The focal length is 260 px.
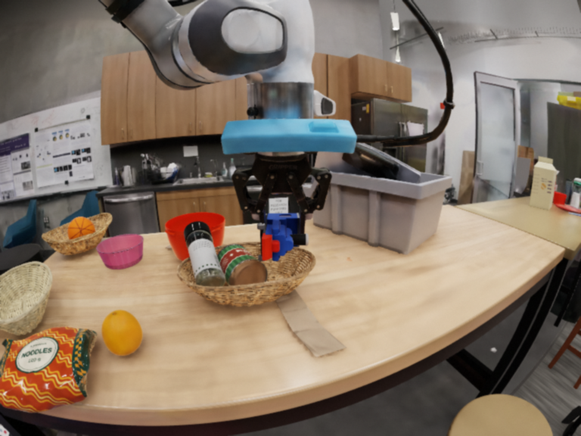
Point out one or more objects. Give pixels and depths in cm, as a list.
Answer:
- orange fruit (115, 330): 24.1 cm
- brown oval basket (272, 288): 35.1 cm
- greyish-beige strip (297, 320): 35.2 cm
- pale yellow basket (27, 325): 22.6 cm
- spice bottle (203, 265): 37.2 cm
- grey plastic bin (368, 212): 60.8 cm

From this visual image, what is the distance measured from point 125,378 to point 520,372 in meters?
2.05

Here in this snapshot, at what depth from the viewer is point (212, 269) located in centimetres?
36.7

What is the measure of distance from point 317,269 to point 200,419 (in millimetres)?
357

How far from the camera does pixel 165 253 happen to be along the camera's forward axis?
22.64 inches

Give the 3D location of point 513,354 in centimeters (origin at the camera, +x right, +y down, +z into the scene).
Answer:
(84.8, 52.0, 63.2)

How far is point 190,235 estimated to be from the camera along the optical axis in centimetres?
41.6

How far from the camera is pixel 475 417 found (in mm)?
386

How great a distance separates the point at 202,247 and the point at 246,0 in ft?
1.14

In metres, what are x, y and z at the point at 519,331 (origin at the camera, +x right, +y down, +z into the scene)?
(0.841, 0.418, 0.626)

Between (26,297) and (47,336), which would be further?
(26,297)

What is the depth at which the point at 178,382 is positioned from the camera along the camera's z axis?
0.23m

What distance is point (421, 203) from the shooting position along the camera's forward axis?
53.5 cm

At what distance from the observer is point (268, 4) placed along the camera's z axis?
0.698 ft

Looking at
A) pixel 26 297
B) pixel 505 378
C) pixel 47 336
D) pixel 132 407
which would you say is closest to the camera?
pixel 132 407

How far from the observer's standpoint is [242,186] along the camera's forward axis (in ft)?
1.17

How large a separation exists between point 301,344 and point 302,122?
0.27 meters

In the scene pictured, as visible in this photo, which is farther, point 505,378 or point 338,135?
point 505,378
